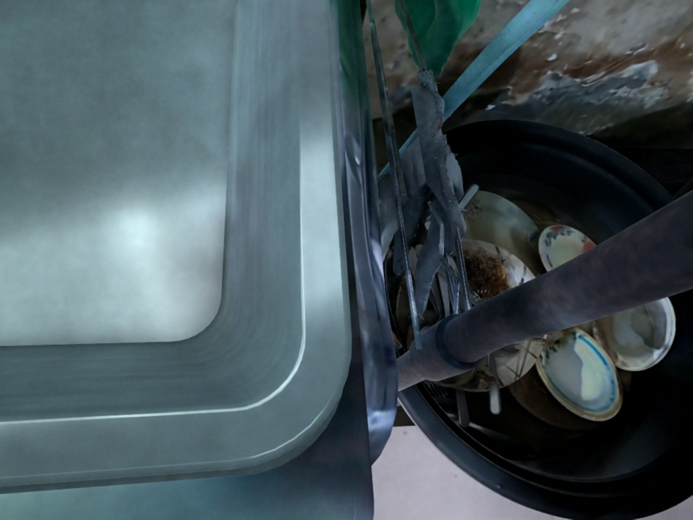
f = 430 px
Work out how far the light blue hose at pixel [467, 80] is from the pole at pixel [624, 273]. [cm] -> approximately 23 centimetres
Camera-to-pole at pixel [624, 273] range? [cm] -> approximately 12 centimetres
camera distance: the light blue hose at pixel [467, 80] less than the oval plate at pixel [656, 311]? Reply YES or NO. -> YES
